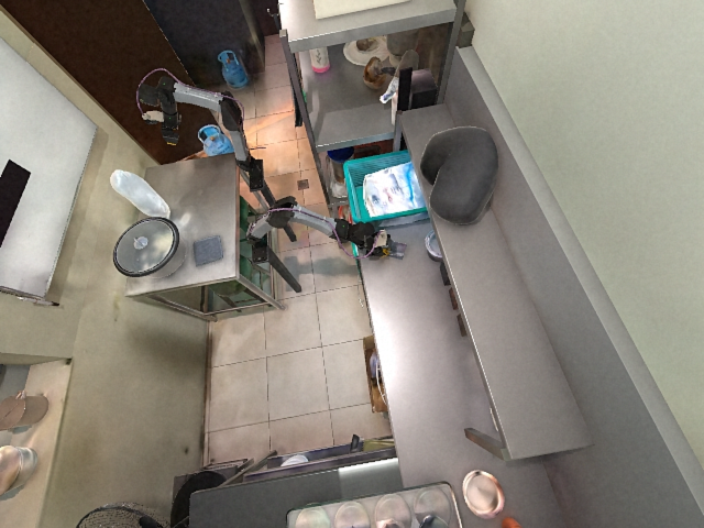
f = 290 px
Operator: Is the stainless steel table at pixel (194,187) or is the round cookware at pixel (142,240) the farther one from the camera?
Robot: stainless steel table
Operator: Determine the distance from the surface at (370,310) to the surface at (406,135). Answer in meters. Just the number.
Robot: 0.72
Operator: Estimate depth: the blue-grey cloth at pixel (204,249). Answer in meters. Just the number.
Robot: 1.43
Operator: I'd like the distance from the camera to the bowl at pixel (488,496). Answer in meters. Just the number.
Robot: 0.92
Operator: Now determine: the surface at (462,476) or the surface at (420,234), which is farther from the camera?
Robot: surface at (420,234)
Operator: I want to know how far the surface at (230,198) is from the camera. Answer in meters. Just the number.
Robot: 1.55
